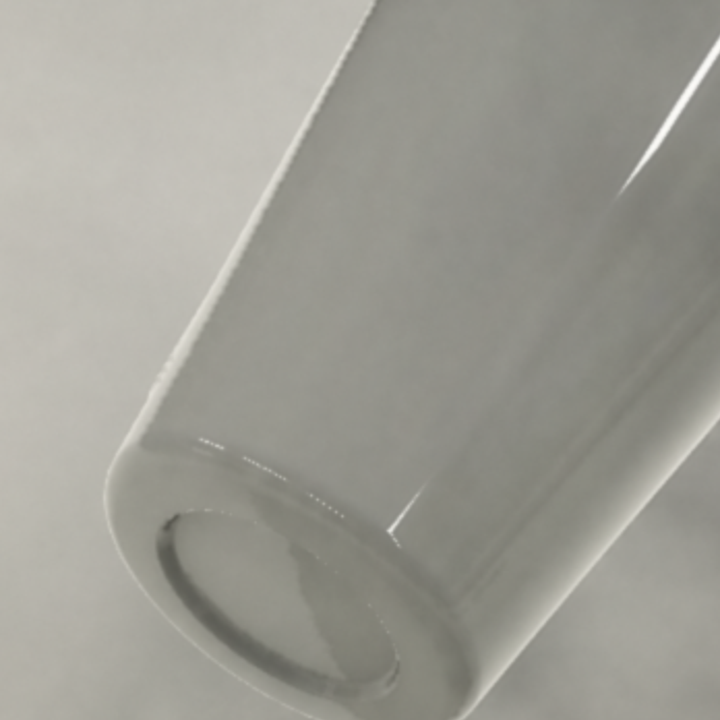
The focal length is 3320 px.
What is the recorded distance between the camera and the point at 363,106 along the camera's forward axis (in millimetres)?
492

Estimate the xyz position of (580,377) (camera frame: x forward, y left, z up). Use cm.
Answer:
(47.1, -3.1, -0.2)

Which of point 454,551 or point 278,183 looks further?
point 278,183

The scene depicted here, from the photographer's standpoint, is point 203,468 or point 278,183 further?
point 278,183

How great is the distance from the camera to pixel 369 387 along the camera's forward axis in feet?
1.509

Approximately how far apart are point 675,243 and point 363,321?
0.049 meters

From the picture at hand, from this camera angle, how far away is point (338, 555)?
0.457 metres

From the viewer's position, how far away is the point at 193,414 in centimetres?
46.5

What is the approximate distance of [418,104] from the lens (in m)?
0.485

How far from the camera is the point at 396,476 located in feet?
1.495

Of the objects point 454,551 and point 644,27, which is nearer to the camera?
point 454,551

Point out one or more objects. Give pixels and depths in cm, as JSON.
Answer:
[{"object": "white mug", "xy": [532, 301], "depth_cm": 46.9}]

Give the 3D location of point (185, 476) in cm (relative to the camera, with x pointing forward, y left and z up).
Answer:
(46.4, 2.4, -1.6)

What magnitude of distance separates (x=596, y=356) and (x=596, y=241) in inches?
0.66

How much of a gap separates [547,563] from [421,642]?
0.90 inches

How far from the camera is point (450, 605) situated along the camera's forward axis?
18.04 inches

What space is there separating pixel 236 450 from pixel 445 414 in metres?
0.029

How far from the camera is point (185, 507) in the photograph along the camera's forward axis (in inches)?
18.53
